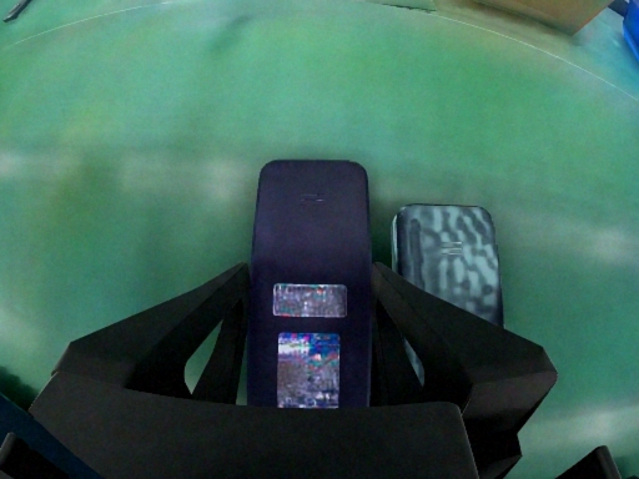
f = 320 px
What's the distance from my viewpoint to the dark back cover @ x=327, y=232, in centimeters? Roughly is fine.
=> 13 cm
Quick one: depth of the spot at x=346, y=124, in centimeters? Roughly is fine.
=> 16 cm
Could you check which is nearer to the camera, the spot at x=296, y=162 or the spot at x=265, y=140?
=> the spot at x=296, y=162
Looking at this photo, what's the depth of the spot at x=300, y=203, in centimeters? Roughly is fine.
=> 13 cm
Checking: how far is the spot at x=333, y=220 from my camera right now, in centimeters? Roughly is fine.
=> 13 cm
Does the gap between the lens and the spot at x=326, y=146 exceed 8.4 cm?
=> yes
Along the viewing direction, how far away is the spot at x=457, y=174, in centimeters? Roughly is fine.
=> 15 cm
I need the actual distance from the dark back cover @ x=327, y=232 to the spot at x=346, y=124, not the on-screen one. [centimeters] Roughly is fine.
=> 7 cm
